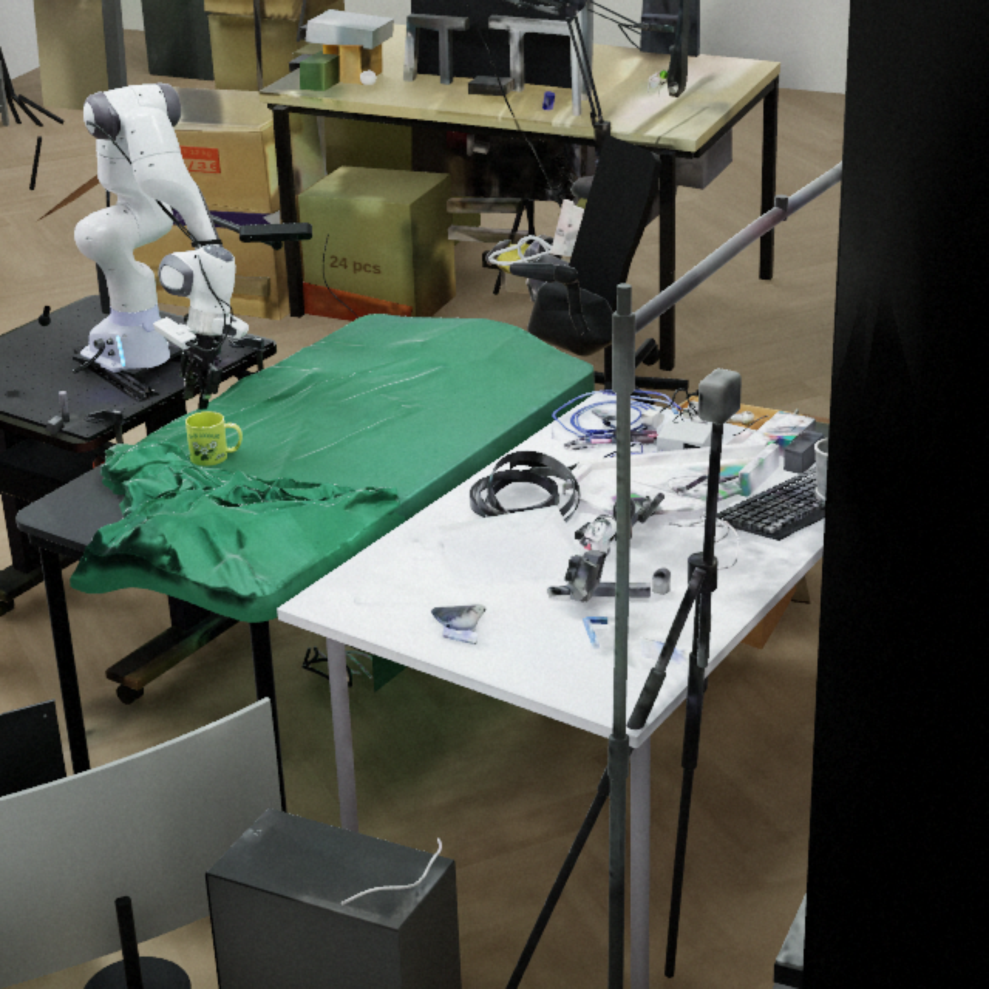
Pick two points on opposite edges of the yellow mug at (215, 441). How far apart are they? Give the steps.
True size ≈ 12.2 cm
Edge pixels: (211, 411), (218, 463)
Size in the image = √((218 − 211)² + (463 − 411)²) = 52 px
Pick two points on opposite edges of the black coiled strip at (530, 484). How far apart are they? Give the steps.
True size ≈ 22.8 cm
Edge pixels: (475, 482), (579, 487)
Size in the image = √((579 − 475)² + (487 − 482)²) = 104 px
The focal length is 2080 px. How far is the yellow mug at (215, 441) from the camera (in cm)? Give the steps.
Depth = focal length × true size / size in the image = 2080 × 12.2 / 52 = 488.0 cm
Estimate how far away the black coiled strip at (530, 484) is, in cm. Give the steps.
Depth = focal length × true size / size in the image = 2080 × 22.8 / 104 = 456.0 cm
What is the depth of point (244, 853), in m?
3.80
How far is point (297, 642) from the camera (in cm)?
537.5
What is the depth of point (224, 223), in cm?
512.6
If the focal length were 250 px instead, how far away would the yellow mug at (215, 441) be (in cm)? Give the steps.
Depth = focal length × true size / size in the image = 250 × 12.2 / 52 = 58.7 cm
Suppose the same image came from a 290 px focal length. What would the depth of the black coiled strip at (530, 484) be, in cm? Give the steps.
Depth = focal length × true size / size in the image = 290 × 22.8 / 104 = 63.6 cm
